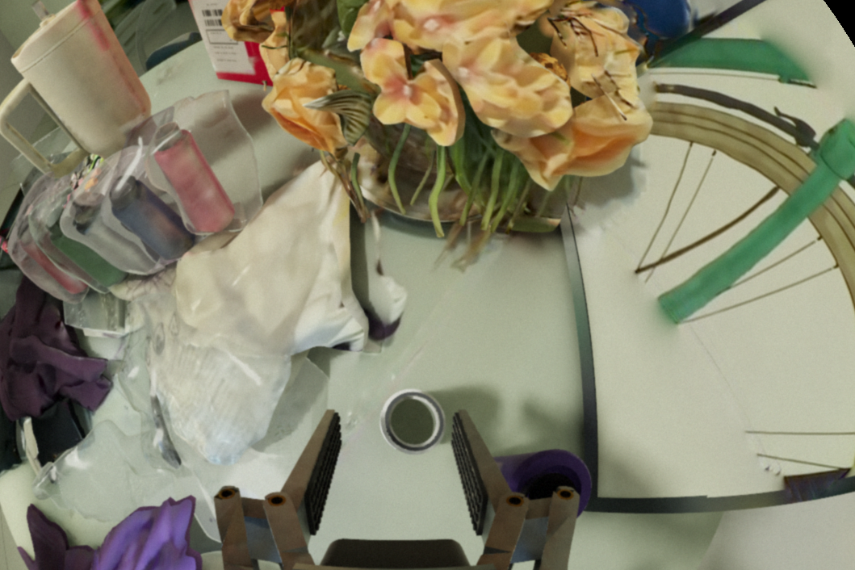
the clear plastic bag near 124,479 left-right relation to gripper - Left.
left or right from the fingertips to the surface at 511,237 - Right.
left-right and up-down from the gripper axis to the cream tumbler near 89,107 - 30 cm left, 25 cm up.
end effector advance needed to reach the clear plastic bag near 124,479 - 7 cm.
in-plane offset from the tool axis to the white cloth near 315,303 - 7 cm left, 5 cm up.
